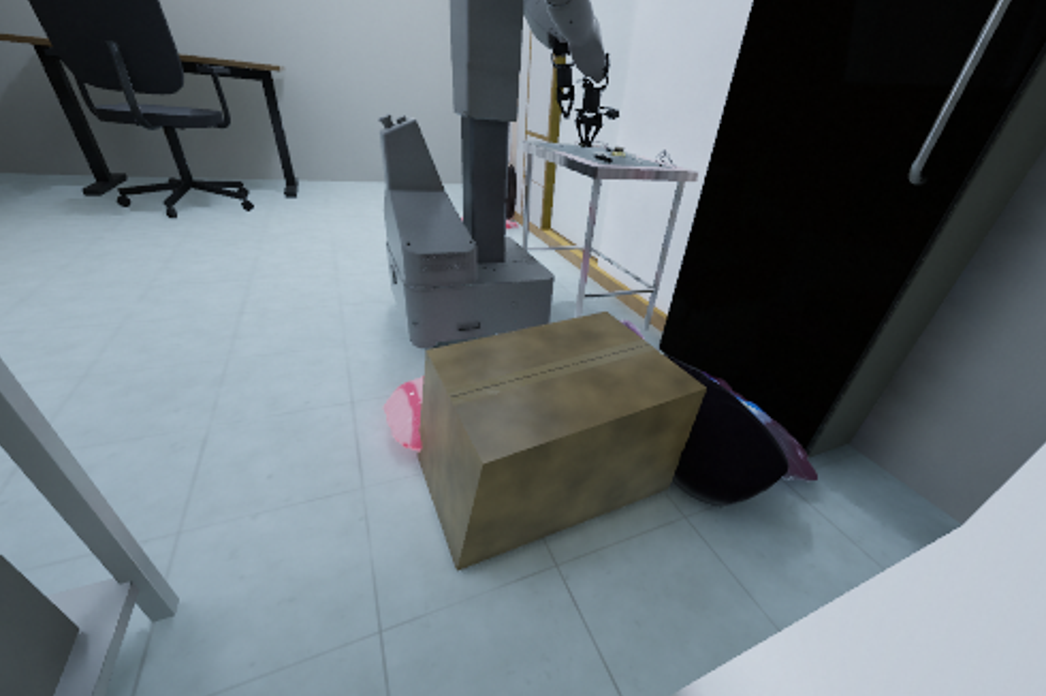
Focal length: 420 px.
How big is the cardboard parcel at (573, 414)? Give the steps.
Actual size ~ 60.6 cm
Edges: (421, 468), (689, 375)
Size in the image = sqrt((689 - 421)**2 + (468 - 375)**2) = 284 px
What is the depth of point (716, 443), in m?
0.922
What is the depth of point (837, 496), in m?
1.048
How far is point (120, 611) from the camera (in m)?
0.578
